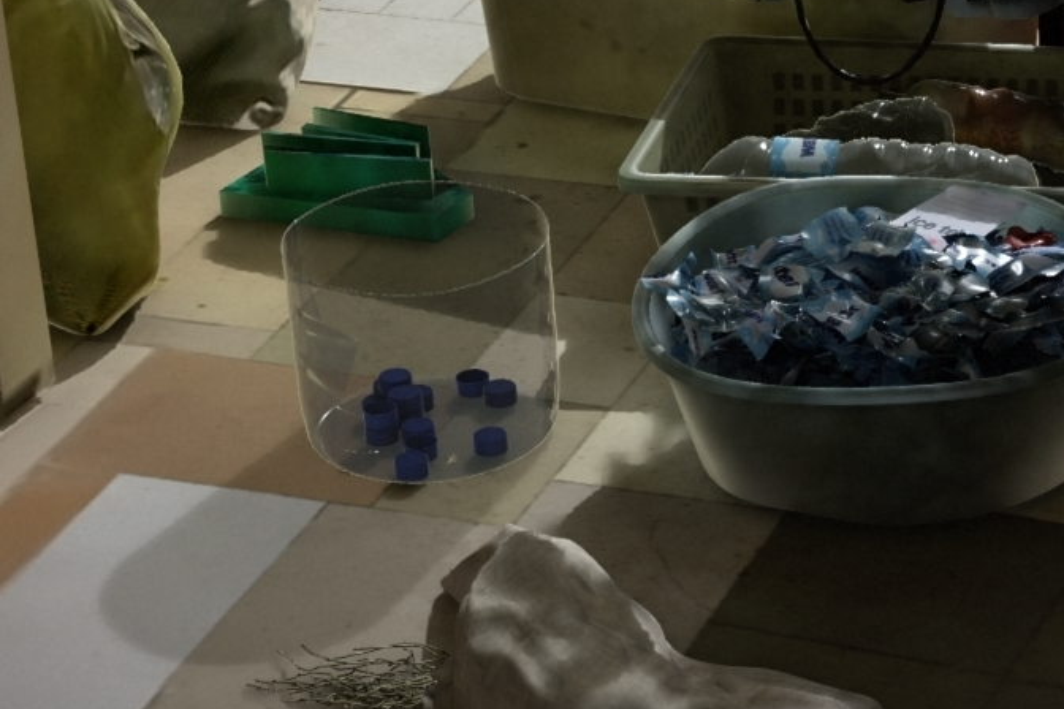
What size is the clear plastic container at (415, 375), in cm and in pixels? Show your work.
True size ≈ 22.7 cm
Edge pixels: (291, 341), (555, 321)
Size in the image = sqrt((555 - 291)^2 + (341 - 321)^2) = 265 px
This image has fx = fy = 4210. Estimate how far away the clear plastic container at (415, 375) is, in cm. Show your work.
Depth = focal length * true size / size in the image = 4210 * 22.7 / 265 = 360.6 cm
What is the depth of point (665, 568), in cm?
348.2
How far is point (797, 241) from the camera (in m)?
3.721
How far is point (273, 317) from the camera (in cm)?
393.3
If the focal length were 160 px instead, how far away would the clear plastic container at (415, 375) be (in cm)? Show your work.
Depth = focal length * true size / size in the image = 160 * 22.7 / 265 = 13.7 cm
